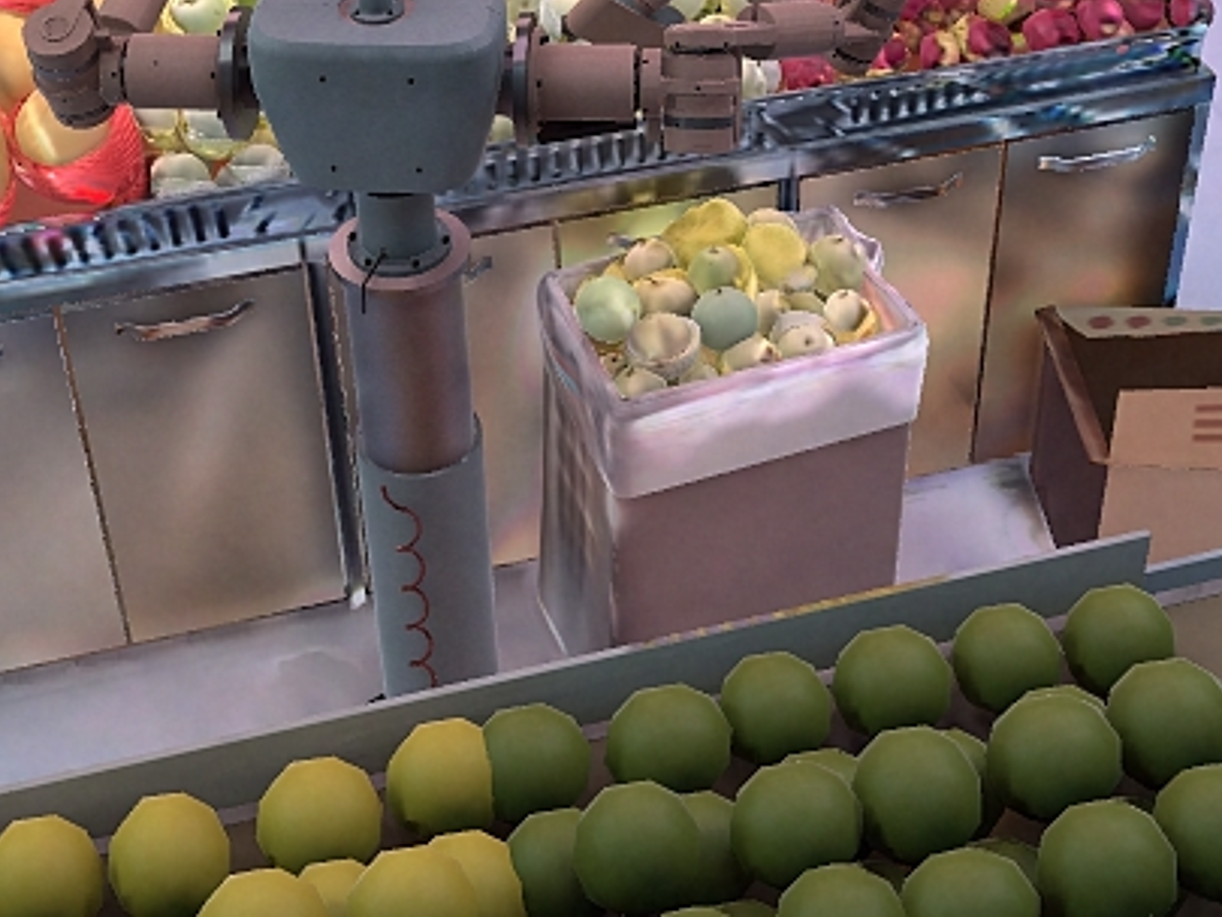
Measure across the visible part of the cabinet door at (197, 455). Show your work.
Real span ~ 36.9 cm
Endpoints: (97, 474), (325, 433)
Span in the image = sqrt((325 - 97)**2 + (474 - 433)**2) = 232 px
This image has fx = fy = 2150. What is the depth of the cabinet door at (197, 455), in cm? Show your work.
Distance = focal length * real span / span in the image = 2150 * 36.9 / 232 = 342.0 cm
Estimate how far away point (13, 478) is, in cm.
341.6
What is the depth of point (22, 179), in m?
3.177
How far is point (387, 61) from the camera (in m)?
2.510
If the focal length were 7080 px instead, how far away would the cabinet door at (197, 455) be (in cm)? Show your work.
Distance = focal length * real span / span in the image = 7080 * 36.9 / 232 = 1126.1 cm
